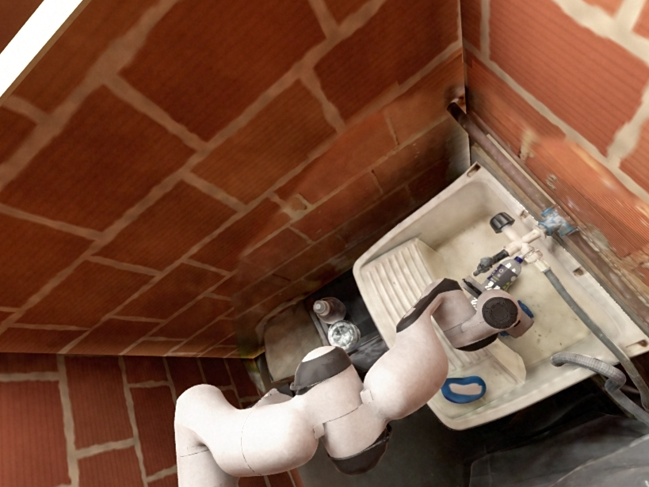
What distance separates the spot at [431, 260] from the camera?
1.087 m.
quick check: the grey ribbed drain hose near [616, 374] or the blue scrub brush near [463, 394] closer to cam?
The grey ribbed drain hose.
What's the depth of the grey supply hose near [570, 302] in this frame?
0.703 m.
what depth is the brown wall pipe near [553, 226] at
0.733 m.
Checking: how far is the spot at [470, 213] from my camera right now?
1.084 m.
